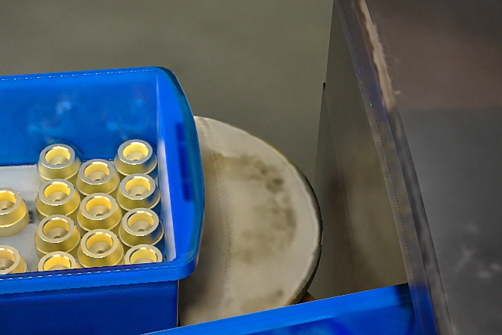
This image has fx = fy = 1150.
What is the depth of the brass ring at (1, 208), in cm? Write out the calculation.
True span: about 4.4 cm
Edge pixels: (5, 187), (5, 237)
Span in pixels = 237 - 187 = 50 px
Depth = focal length * true span / span in pixels = 1150 * 4.4 / 50 = 101.2 cm
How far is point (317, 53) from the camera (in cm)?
185.5
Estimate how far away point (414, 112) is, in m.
0.670
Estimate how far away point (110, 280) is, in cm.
86.1
